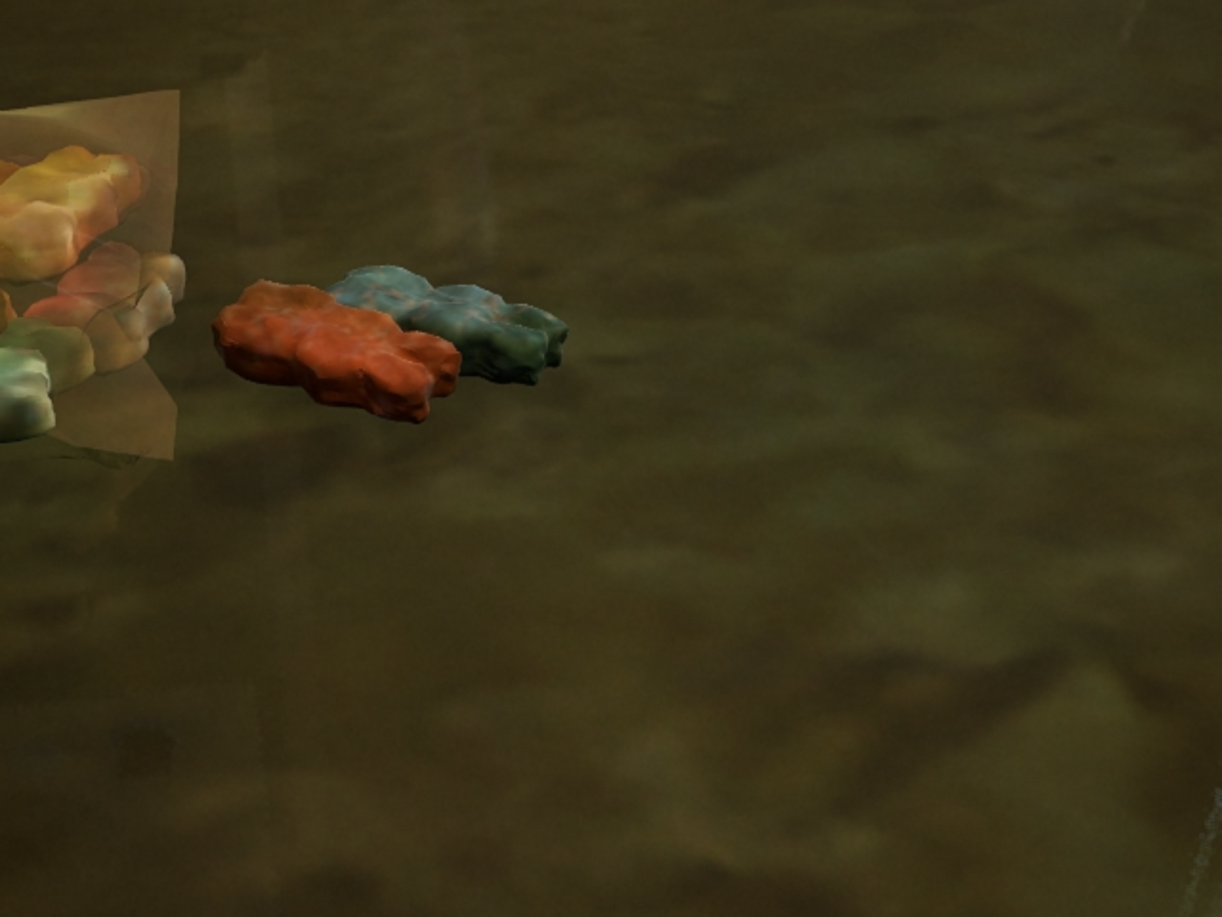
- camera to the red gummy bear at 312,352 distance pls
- 8.0 inches
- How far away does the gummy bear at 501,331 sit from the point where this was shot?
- 8.2 inches
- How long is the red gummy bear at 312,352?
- 1.2 inches
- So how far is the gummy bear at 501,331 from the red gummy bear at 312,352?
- 0.9 inches
